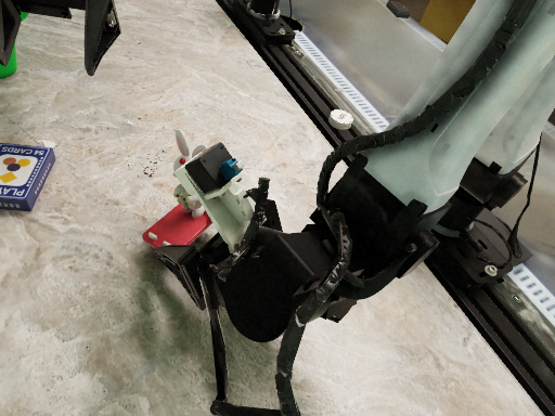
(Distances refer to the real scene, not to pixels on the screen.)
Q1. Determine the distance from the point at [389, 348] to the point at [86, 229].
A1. 36.2 cm.

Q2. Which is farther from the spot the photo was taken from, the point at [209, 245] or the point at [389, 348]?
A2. The point at [389, 348].

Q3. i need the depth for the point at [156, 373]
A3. 36.3 cm.

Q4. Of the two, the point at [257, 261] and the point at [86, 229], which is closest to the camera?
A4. The point at [257, 261].

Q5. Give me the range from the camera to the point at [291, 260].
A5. 24.9 cm.

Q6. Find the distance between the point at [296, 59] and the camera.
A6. 80.6 cm.

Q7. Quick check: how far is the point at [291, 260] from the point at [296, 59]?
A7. 65.2 cm.

